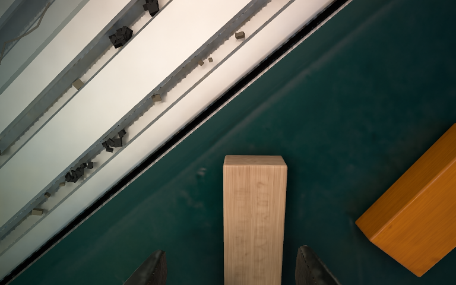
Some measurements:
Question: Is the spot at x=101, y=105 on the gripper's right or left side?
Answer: Left

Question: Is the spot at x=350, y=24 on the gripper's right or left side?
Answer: Right

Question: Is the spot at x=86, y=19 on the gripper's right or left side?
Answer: Left

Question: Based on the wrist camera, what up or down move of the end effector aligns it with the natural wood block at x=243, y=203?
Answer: Up 1.8 centimeters

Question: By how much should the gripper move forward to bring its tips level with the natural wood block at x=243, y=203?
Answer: 1.2 centimeters

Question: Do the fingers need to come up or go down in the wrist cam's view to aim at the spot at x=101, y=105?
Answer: Up

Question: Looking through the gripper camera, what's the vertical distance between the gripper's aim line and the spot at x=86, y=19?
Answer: Up 8.2 centimeters

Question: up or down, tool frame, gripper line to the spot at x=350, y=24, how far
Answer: Up 8.1 centimeters

